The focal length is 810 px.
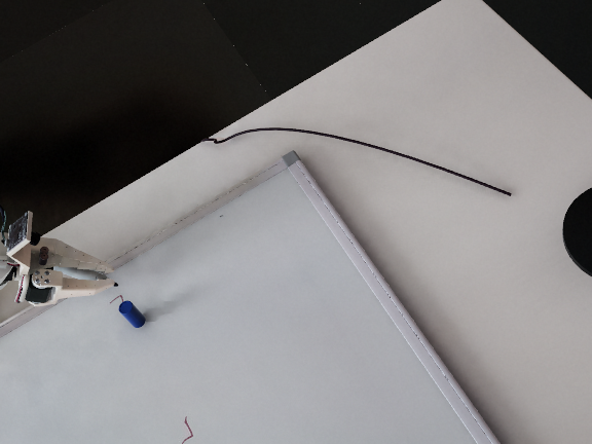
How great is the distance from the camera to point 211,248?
0.931 metres

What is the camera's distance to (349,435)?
2.579 ft

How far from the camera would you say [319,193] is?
3.062ft

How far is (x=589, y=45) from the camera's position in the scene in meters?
1.883

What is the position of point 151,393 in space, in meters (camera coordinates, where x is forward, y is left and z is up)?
(0.855, 0.152, -0.181)

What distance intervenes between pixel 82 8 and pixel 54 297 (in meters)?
1.680

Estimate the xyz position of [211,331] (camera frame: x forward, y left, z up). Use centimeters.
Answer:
(87.7, 9.2, -11.8)

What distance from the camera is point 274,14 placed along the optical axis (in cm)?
216.3

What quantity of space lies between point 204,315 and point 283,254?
110 millimetres

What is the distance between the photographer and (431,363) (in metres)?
0.803

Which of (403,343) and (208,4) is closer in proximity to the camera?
(403,343)

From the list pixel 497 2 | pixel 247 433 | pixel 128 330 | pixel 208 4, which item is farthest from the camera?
pixel 208 4

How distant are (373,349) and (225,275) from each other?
0.190 m

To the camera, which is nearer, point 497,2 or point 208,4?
point 497,2

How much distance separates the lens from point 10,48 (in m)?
2.337

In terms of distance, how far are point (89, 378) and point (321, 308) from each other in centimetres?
26.3

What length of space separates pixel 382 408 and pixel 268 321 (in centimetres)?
15.5

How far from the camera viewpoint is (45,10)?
2.389 meters

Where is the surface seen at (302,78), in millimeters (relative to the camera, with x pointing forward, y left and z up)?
(2028, -16, 357)

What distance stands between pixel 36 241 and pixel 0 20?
182.6cm

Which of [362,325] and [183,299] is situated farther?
[183,299]

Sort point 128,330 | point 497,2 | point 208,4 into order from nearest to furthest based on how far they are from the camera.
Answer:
1. point 128,330
2. point 497,2
3. point 208,4

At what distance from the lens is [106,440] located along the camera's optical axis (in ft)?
2.753
